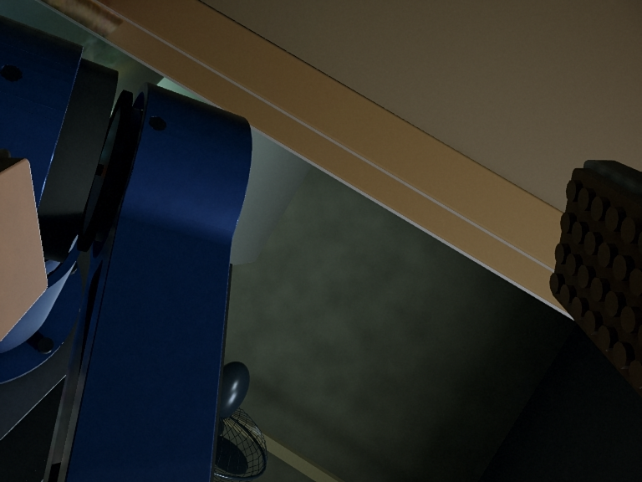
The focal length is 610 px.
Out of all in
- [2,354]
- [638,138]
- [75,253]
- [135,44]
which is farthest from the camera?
[135,44]

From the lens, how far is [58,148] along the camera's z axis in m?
0.215

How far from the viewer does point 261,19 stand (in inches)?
39.16

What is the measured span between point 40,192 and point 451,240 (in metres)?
0.849

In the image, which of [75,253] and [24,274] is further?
[75,253]

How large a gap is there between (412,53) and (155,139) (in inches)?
32.12

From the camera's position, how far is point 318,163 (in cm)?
101.9

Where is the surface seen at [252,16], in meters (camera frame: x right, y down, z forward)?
(-0.112, -0.369, 0.996)

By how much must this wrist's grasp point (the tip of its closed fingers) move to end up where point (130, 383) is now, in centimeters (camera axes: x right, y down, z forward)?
(-6.0, 5.4, 10.0)

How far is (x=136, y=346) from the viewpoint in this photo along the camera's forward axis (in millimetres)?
208

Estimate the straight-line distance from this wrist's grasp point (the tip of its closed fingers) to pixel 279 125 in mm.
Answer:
944

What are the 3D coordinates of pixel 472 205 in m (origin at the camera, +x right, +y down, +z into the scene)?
(0.240, -0.056, 0.958)

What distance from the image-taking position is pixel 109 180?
0.751 ft

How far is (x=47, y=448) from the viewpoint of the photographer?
0.430 metres

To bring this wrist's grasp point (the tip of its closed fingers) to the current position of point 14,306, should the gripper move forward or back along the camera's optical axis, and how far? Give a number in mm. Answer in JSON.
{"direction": "back", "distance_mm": 21}

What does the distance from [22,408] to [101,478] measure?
0.793 ft

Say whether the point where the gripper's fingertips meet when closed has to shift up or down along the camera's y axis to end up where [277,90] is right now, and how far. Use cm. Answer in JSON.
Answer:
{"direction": "up", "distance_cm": 23.7}

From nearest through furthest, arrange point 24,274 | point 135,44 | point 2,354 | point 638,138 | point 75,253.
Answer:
point 24,274
point 75,253
point 2,354
point 638,138
point 135,44

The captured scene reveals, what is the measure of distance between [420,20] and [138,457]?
0.913m

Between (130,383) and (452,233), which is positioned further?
(452,233)

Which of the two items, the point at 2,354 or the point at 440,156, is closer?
the point at 2,354

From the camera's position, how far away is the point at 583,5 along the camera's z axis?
95.0cm

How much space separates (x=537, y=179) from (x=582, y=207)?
0.935 metres

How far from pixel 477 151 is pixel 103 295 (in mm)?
841

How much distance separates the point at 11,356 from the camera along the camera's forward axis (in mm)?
391

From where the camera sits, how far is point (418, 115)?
0.975 m

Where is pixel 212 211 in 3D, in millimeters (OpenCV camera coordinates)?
(-43, -12, 240)
